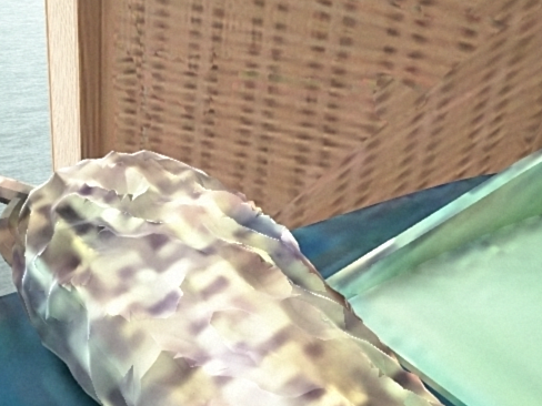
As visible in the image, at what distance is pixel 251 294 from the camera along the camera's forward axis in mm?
108

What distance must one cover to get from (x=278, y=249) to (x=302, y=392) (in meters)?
0.034

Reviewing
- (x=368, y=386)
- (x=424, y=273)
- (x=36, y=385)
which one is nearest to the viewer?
(x=368, y=386)

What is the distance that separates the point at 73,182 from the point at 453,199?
4.81 inches

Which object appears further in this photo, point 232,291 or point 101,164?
point 101,164

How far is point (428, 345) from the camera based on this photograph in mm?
154

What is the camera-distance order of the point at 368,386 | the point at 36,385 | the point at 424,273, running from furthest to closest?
the point at 424,273 → the point at 36,385 → the point at 368,386

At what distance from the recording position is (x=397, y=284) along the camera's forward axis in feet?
0.567

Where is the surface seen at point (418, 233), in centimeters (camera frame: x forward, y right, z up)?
(17.5, 3.4, -0.7)

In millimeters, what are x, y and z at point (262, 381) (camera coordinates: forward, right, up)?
(94, -1, -22)

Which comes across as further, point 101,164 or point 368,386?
point 101,164

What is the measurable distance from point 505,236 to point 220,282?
112 mm

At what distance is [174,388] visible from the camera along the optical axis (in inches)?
3.90

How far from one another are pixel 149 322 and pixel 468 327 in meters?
0.083

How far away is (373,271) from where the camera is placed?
0.170 metres

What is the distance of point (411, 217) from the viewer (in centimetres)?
20.6

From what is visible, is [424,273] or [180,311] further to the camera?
[424,273]

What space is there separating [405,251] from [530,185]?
4.6 centimetres

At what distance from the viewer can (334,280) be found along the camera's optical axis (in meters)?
0.166

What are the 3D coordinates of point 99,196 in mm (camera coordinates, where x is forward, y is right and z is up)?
(130, -30, 1)

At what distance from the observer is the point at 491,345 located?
0.156 metres

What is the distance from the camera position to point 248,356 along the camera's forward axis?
0.316 ft
